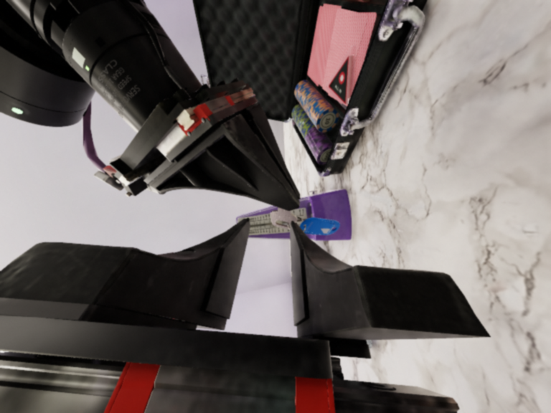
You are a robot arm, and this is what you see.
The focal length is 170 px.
viewer distance to the spot at column 547, row 57: 9.5 centimeters
deeper object, the blue key tag located at column 314, row 227 vs the pink playing cards located at column 341, row 43: the pink playing cards
3D dist the pink playing cards located at column 341, row 43 to the blue key tag located at column 314, row 227: 24.5 centimeters
